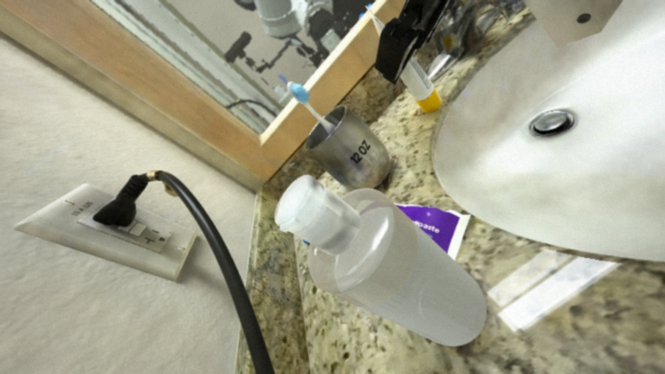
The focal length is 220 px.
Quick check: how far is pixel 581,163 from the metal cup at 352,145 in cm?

Approx. 30.2 centimeters.

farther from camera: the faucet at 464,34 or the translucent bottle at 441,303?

The faucet.

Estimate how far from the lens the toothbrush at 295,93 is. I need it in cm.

Approx. 20.4 centimeters.

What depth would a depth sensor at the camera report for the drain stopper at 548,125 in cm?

Approx. 34.4 centimeters.

